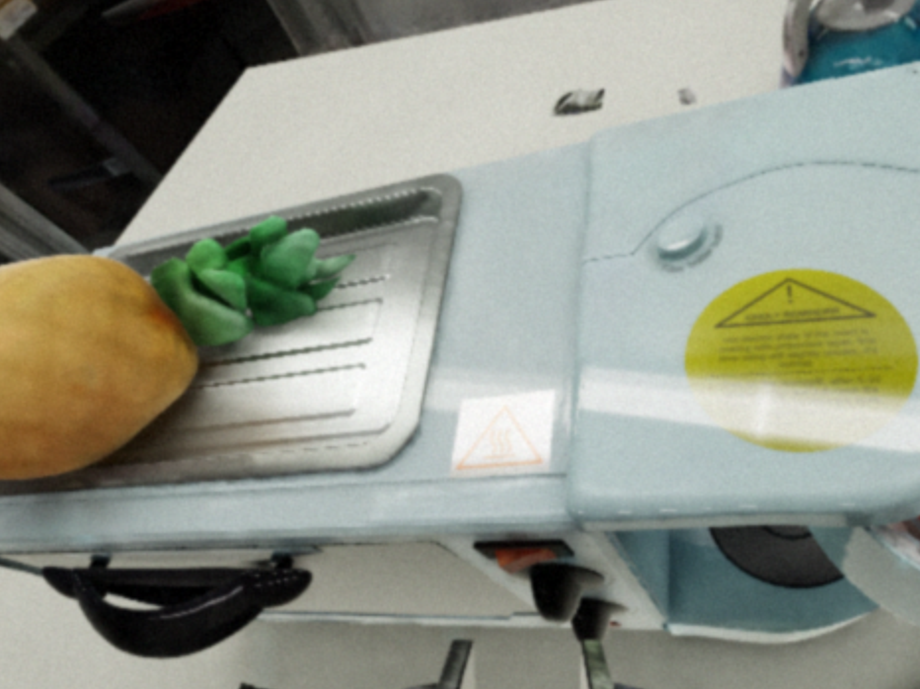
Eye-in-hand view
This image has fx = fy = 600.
* **gap fingertips the toy pineapple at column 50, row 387:** 19.8 centimeters.
* **the surface at column 818, row 162 lateral side relative to the gripper:** Right.
* **Vertical gripper aim correction toward the surface at column 99, row 453 (wrist cam):** Up.
* **hand lateral shift for the surface at column 549, row 235:** Right: 0.7 centimeters.
* **the surface at column 549, row 235 ahead of fingertips along the approach axis:** 4.8 centimeters.
* **Up/down (gripper camera) from the tool axis to the surface at column 818, row 162:** Up.
* **side offset from the fingertips to the surface at column 99, row 453:** Left: 17.6 centimeters.
